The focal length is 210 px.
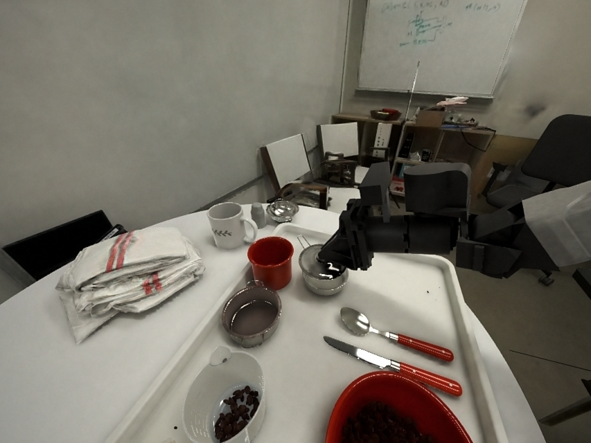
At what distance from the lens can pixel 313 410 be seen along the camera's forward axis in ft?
0.92

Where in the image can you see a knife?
[396, 365]

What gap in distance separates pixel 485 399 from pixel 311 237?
0.43 m

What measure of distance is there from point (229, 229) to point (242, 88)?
0.88 metres

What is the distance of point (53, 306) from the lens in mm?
447

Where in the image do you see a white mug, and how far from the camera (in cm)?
(235, 233), 53.7 cm

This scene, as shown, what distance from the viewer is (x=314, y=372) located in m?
0.32

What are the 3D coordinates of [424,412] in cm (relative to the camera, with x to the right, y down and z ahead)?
(16.6, 24.1, 24.4)

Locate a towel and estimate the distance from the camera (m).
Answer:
(147, 253), 0.435 m

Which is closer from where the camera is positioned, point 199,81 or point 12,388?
point 12,388

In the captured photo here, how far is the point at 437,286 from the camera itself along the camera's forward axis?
0.43 meters

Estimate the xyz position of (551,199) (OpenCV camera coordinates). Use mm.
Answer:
(252, -22, 174)

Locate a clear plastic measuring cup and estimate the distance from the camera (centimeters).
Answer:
(231, 369), 29.0 centimeters

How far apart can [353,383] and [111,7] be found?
40.70 inches

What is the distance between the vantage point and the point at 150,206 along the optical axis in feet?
2.83

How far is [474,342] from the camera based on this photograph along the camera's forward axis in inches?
12.19

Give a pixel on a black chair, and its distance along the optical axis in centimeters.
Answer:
(517, 193), 135.3 centimeters

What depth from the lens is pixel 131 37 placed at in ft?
2.24

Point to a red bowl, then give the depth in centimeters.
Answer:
[430,405], 23.8 centimeters

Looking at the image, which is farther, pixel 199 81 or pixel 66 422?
pixel 199 81

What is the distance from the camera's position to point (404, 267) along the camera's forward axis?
0.48 metres

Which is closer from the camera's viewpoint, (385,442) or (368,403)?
(385,442)

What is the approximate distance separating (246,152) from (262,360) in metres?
1.09
